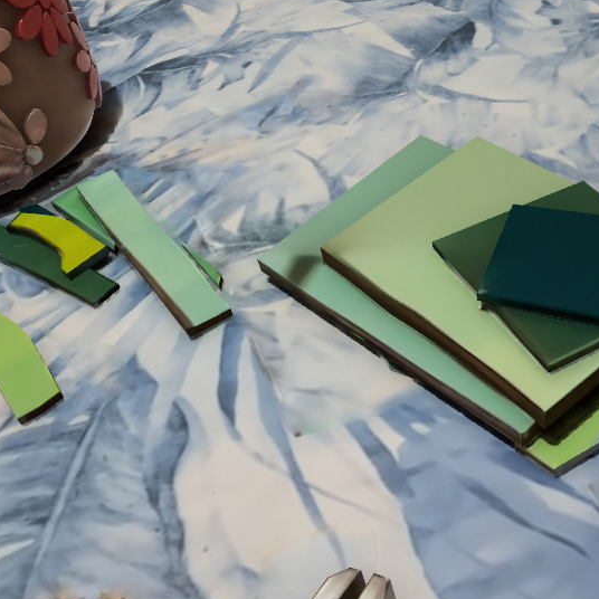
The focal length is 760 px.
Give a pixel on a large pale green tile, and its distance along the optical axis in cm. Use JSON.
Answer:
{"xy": [406, 268], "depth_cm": 30.4}

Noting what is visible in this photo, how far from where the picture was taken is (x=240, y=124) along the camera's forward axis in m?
0.465

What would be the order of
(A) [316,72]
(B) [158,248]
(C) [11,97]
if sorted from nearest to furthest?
(B) [158,248]
(C) [11,97]
(A) [316,72]

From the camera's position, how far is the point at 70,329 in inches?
14.13

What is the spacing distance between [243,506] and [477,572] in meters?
0.083

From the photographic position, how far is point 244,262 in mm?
366

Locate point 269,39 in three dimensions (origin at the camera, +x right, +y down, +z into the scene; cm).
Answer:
(-2.1, -18.5, 54.5)

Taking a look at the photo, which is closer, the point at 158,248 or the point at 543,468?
the point at 543,468

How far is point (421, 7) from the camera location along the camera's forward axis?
1.735 ft

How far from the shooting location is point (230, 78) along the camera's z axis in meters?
0.514

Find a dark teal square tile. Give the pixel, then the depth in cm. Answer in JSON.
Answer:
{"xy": [595, 259], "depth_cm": 27.3}

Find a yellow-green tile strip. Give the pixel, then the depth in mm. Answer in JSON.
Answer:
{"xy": [77, 247], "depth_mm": 391}

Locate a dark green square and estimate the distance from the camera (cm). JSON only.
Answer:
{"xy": [576, 343], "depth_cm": 25.2}

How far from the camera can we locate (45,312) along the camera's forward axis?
37.3cm

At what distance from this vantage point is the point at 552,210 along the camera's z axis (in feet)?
0.978

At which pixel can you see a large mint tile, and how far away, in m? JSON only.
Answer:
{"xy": [287, 266], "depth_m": 0.336}

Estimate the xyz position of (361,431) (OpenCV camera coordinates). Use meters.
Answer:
(0.023, 0.049, 0.278)

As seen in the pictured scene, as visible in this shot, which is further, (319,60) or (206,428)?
(319,60)

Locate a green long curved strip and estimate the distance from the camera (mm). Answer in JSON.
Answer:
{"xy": [9, 376], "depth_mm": 335}

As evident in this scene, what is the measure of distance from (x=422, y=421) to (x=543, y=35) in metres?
0.297

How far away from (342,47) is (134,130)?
0.487 ft

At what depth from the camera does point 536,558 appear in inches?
9.01

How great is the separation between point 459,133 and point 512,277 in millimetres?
152
